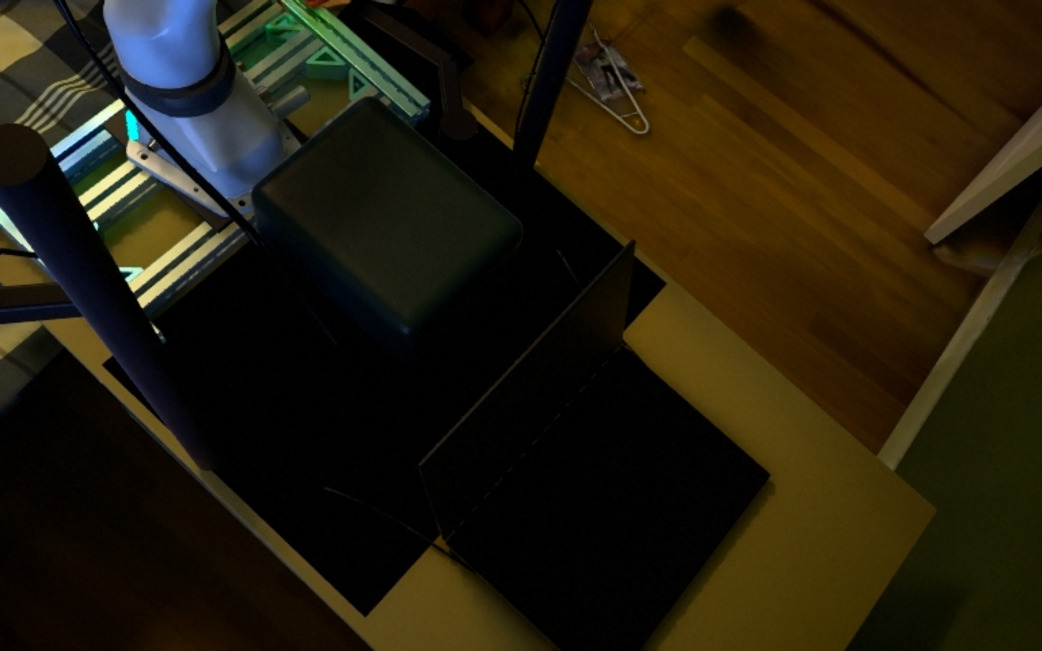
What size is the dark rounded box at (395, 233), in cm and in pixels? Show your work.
True size ≈ 27.6 cm
Edges: (300, 147), (473, 304)
Apparent size = √((473 - 300)² + (304 - 147)²) = 234 px
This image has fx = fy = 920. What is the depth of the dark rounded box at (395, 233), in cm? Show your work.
Depth = focal length × true size / apparent size = 920 × 27.6 / 234 = 108.5 cm
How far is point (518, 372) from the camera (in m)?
0.932
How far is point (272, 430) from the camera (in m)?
1.090
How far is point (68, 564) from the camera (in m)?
1.663
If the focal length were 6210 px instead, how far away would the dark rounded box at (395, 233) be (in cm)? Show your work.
Depth = focal length × true size / apparent size = 6210 × 27.6 / 234 = 732.5 cm
